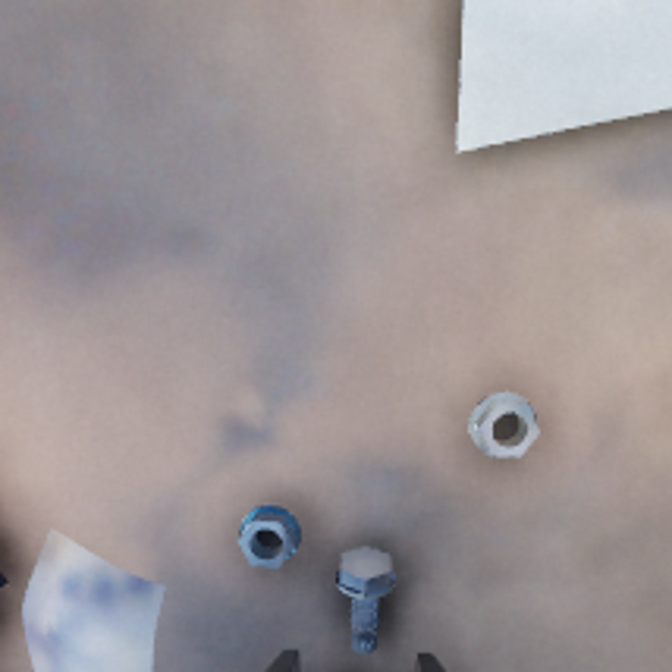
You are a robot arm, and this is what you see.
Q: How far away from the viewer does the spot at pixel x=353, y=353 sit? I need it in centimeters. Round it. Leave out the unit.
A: 11
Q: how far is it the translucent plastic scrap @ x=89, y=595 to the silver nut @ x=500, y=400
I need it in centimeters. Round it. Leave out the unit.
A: 9
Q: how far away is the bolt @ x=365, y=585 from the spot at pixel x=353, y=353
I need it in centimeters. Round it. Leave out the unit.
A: 5
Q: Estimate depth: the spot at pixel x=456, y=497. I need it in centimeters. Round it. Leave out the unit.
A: 11
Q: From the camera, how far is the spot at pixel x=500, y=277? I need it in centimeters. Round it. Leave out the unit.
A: 11
